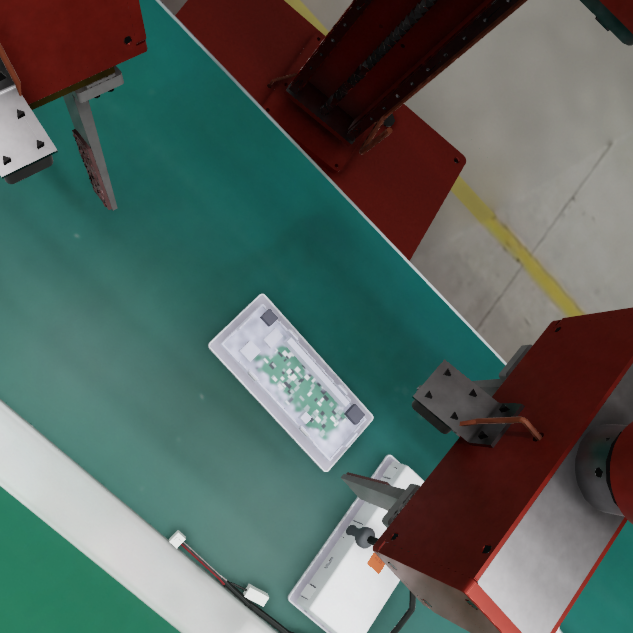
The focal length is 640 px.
Which has the larger distance to the camera, the spot at pixel [354, 100] or the cable at [254, 593]?
A. the spot at pixel [354, 100]
B. the cable at [254, 593]
A
Which has the larger distance to the camera, the spot at pixel [372, 83] or the spot at pixel [155, 162]?
A. the spot at pixel [372, 83]
B. the spot at pixel [155, 162]
A
Which has the larger distance to the camera, the spot at pixel [325, 32] or the spot at pixel [66, 114]?
A. the spot at pixel [66, 114]
B. the spot at pixel [325, 32]
B
